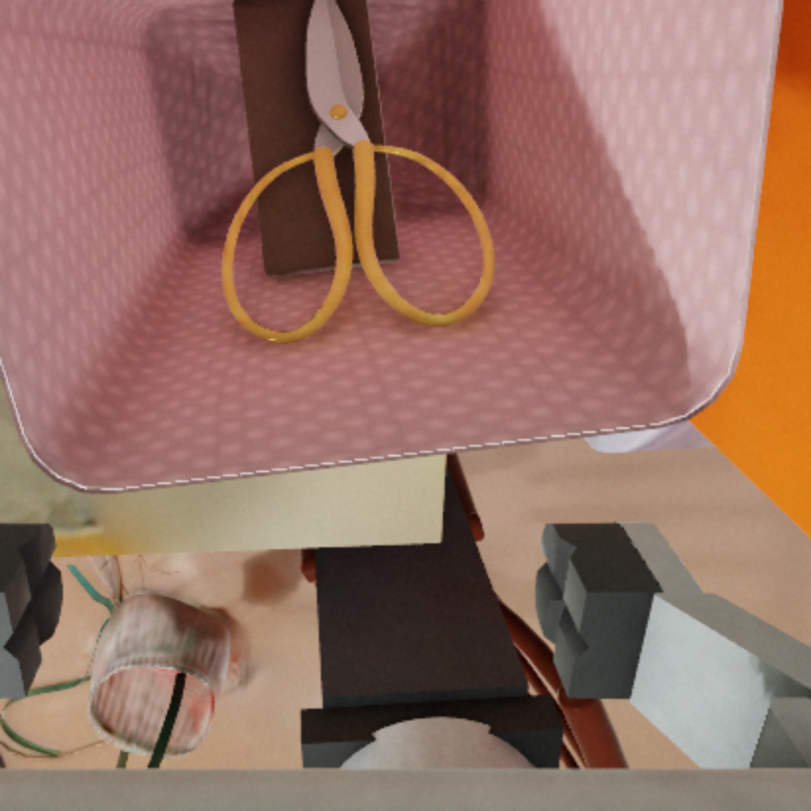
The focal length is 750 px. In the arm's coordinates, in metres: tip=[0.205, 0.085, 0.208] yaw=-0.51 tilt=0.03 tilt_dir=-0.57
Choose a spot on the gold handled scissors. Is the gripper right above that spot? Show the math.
Gold handled scissors: at (331, 40)
Spot straight below the gripper: (290, 185)
Error right in the picture ≈ 0.021 m
Error up in the picture ≈ 0.070 m
Picture right, in the arm's axes = (cos(yaw), sin(yaw)) = (cos(-0.51), sin(-0.51)) = (0.873, -0.488)
Picture up, in the arm's axes = (-sin(yaw), cos(yaw)) = (0.488, 0.873)
Move = error right × picture right + error up × picture up = 0.021 × (0.873, -0.488) + 0.070 × (0.488, 0.873) = (0.052, 0.051) m
Goal = tip + move = (0.205, 0.085) + (0.052, 0.051) = (0.257, 0.136) m
Length of the move = √(0.052² + 0.051²) = 0.073 m
Lined up (within 0.02 m)? 0.073 ≥ 0.02, so no
